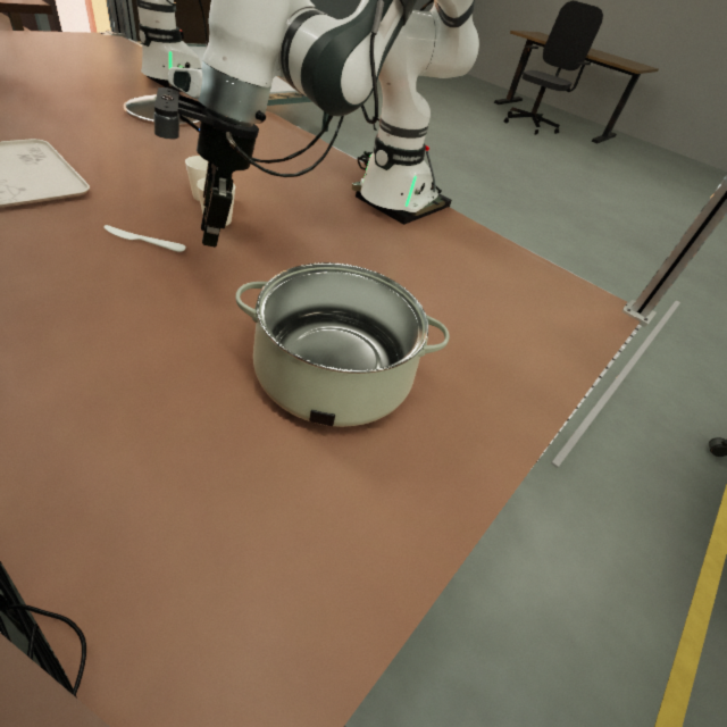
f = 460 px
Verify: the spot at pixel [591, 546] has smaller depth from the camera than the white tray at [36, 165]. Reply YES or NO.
NO
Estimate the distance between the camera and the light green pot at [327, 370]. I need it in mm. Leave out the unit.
567
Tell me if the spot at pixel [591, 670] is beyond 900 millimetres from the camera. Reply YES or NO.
YES
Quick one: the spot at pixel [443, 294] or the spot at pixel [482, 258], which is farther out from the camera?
spot at pixel [482, 258]
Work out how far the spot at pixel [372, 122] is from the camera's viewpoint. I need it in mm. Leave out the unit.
600
